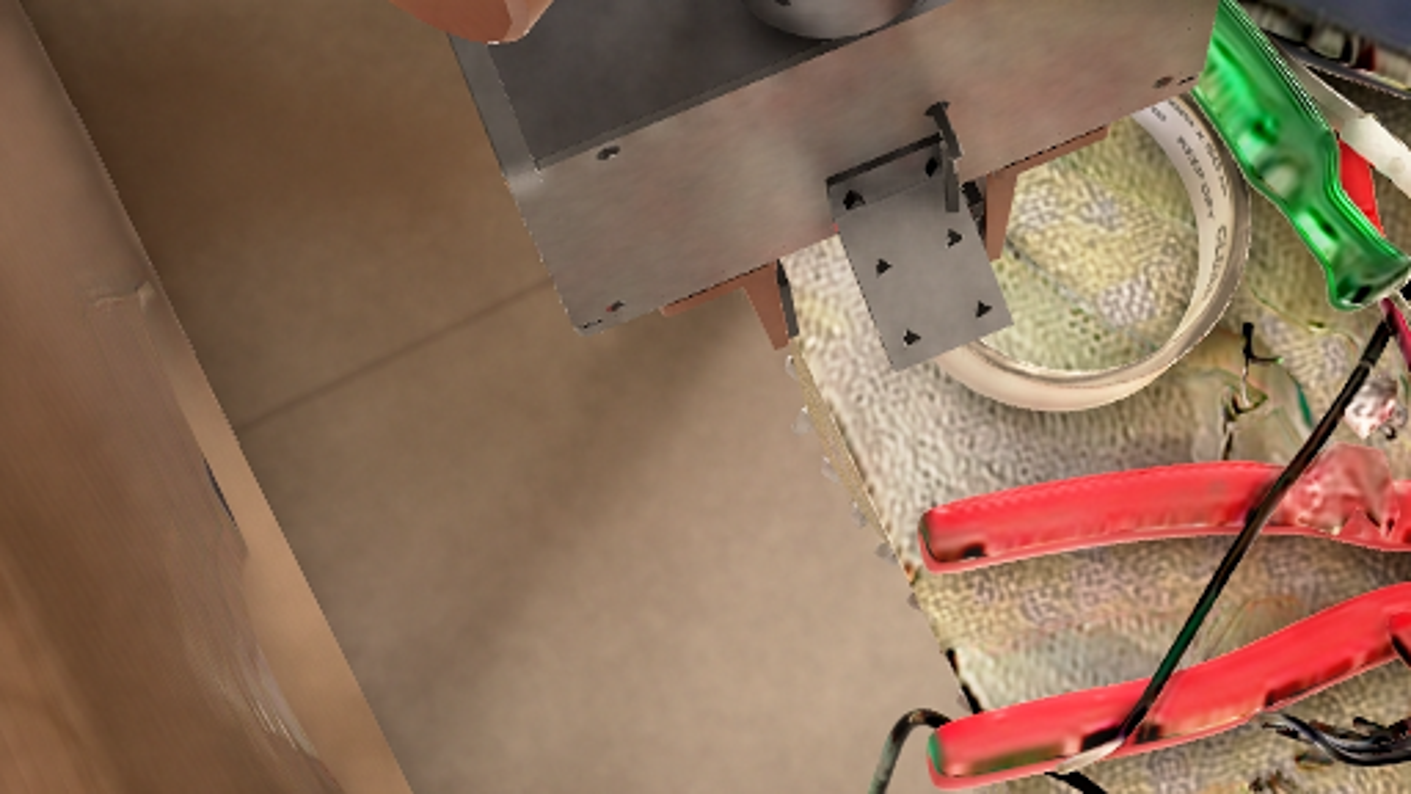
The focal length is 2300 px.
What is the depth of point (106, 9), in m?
1.47
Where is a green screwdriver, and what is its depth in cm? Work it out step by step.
Pixel: (1241, 114)
Edge pixels: (1264, 195), (1339, 146)
Apparent size = √((1339 - 1264)² + (195 - 146)²) = 90 px
Real size ≈ 2.2 cm
Distance from the camera = focal length × real size / apparent size = 2300 × 2.2 / 90 = 56.2 cm
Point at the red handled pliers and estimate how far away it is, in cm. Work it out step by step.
Pixel: (1103, 505)
Edge pixels: (917, 538), (1270, 490)
Apparent size = √((1270 - 917)² + (538 - 490)²) = 356 px
Real size ≈ 8.9 cm
Distance from the camera = focal length × real size / apparent size = 2300 × 8.9 / 356 = 57.5 cm
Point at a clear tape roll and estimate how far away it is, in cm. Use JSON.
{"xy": [1186, 128], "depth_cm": 59.6}
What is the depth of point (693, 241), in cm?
46.5
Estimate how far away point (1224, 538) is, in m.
0.60
